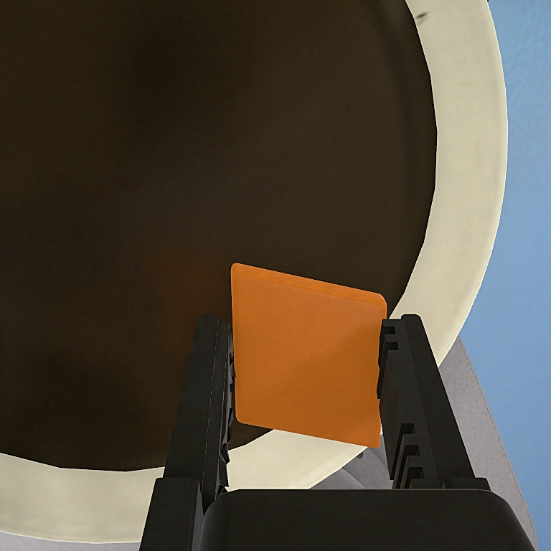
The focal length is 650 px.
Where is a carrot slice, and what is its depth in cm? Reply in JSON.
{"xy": [305, 372], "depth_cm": 12.7}
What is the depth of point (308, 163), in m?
0.169
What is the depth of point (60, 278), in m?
0.148
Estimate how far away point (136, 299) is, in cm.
15.5
